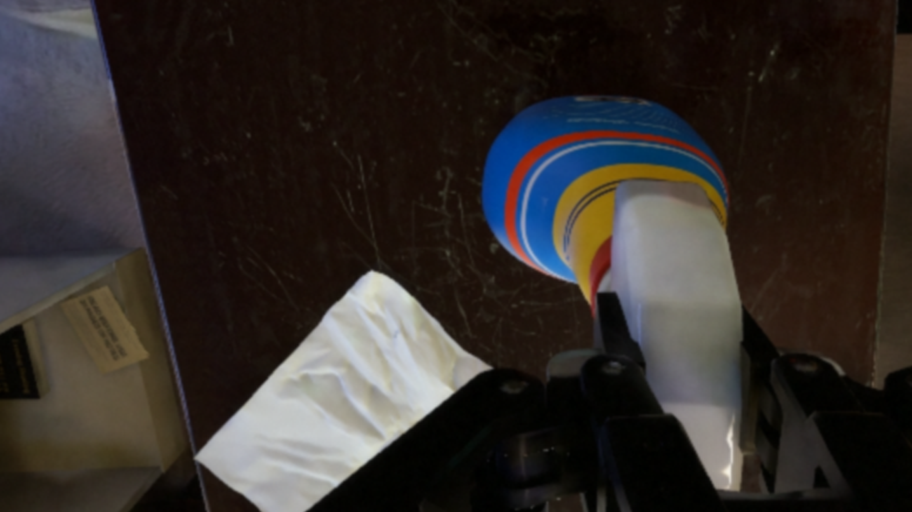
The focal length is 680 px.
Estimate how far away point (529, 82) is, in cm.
41.7
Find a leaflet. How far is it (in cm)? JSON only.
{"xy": [105, 342], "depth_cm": 122.8}
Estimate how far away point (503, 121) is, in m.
0.42
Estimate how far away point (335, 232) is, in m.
0.44
